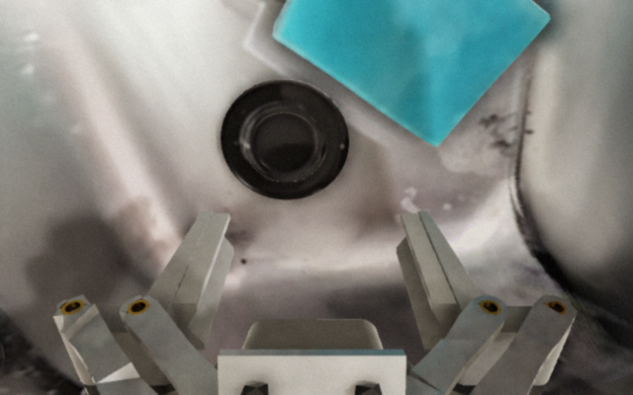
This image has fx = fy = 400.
I want to know how far the spot at (x=588, y=86) is from the camera. I need it in centimeters. No need to be exact.
It's about 20 cm away.
what's the real distance the spot at (x=583, y=339) to the black disc at (x=306, y=149)
I need it in centimeters. No need to be exact.
19 cm
Find the depth of the spot at (x=393, y=348). I need it in centimeters. No need to be exact.
Roughly 23 cm.
Measure the spot at (x=289, y=66) to the spot at (x=135, y=167), straight line. I need it in centimeters. No need to be exact.
My estimate is 11 cm.
Is distance camera to the black disc at (x=306, y=149) smaller than 30 cm?
yes
